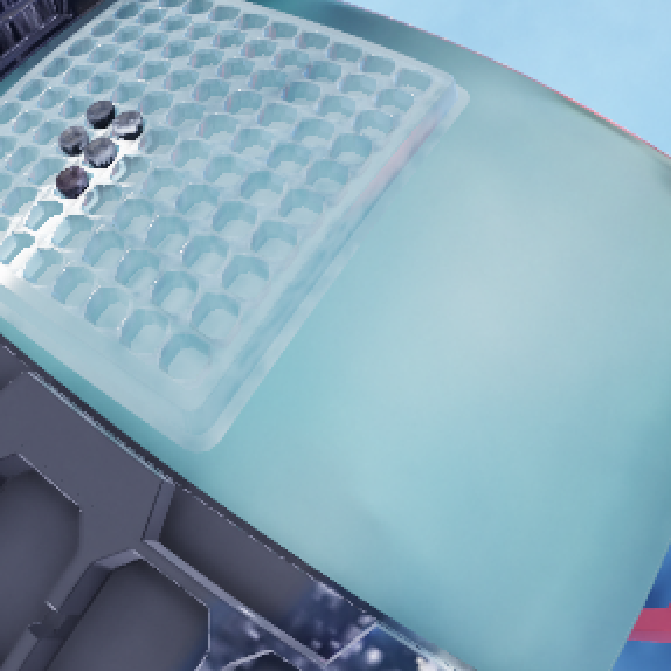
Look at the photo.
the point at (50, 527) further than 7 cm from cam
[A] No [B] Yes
[B] Yes
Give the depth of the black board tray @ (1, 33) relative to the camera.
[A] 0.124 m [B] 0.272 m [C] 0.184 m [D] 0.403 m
[B] 0.272 m
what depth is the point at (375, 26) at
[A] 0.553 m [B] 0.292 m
[B] 0.292 m
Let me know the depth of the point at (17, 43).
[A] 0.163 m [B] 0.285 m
[B] 0.285 m
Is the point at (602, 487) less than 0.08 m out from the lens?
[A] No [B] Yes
[A] No
